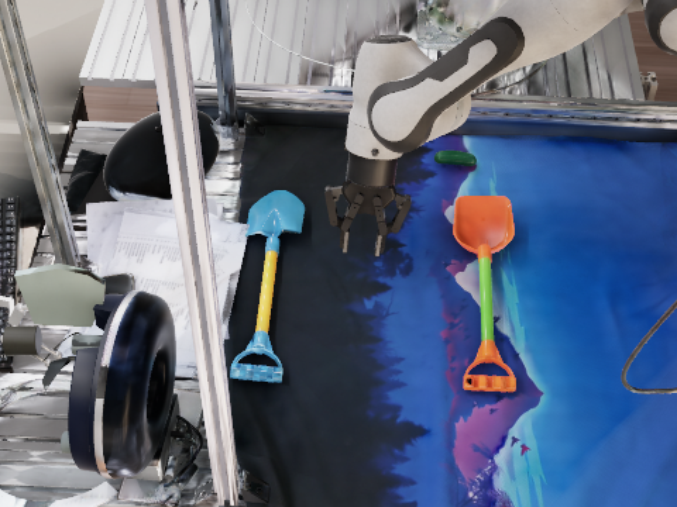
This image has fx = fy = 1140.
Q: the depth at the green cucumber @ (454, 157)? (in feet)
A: Around 6.7 ft
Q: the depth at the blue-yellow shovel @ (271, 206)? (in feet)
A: Around 6.4 ft
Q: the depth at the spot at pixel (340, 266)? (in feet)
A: Around 6.2 ft
